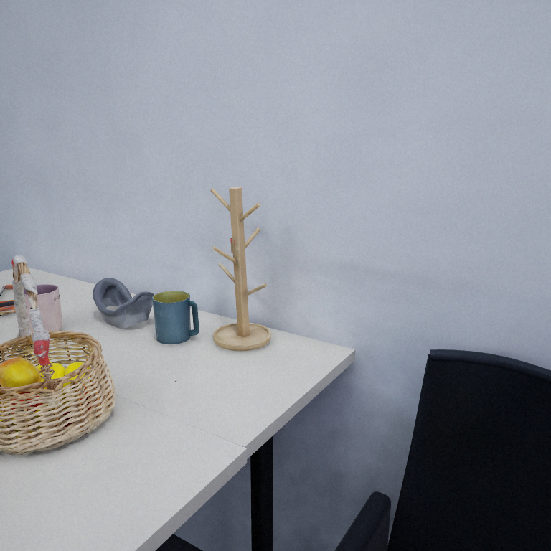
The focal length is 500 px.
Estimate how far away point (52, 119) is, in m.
1.401
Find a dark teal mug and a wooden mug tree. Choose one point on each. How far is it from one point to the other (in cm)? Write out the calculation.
Dark teal mug: at (173, 323), depth ≈ 105.9 cm
Wooden mug tree: at (250, 339), depth ≈ 107.7 cm
Difference in the image plane ≈ 16.5 cm
Depth difference = 107.7 − 105.9 = 1.8 cm
Straight-line distance = √(difference in the image plane² + depth difference²) = √(16.5² + 1.8²) = 16.6 cm
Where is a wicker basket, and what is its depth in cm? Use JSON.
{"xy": [26, 445], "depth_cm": 70.2}
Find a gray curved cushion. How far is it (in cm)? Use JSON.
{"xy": [131, 310], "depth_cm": 112.8}
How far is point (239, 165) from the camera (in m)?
1.099
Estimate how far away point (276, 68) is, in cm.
99.5
